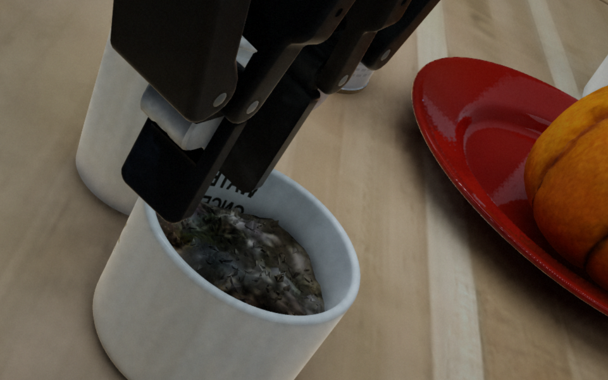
Out of the spot at pixel 589,334 and the small white mug near 228,344, which is closer in?
The small white mug near 228,344.

Out of the spot at pixel 338,116 and the spot at pixel 145,193, which is closer in?
The spot at pixel 145,193.

Out of the spot at pixel 176,215 and the spot at pixel 61,14, which is closer in?
The spot at pixel 176,215.

Out of the spot at pixel 467,269 and the spot at pixel 601,30, which is closer in?
The spot at pixel 467,269.

Please give distance of the spot at pixel 338,116 from the small white mug near 228,344. Answer in centimeters.
25.9 centimeters.

how far apart the spot at pixel 589,334 and the spot at pixel 61,14
Answer in centimeters.
31.5 centimeters.

